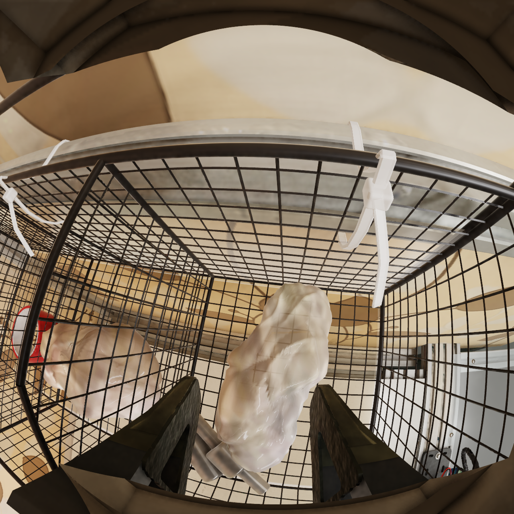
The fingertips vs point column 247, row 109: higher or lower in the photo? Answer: Lower.
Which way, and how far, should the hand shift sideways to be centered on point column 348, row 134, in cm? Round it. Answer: Right: 3 cm.
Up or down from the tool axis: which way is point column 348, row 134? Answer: Up.
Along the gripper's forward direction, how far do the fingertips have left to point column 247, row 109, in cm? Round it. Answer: 3 cm.
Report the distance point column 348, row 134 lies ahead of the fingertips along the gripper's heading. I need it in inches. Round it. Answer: 1 in.
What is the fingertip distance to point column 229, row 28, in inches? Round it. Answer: 5 in.
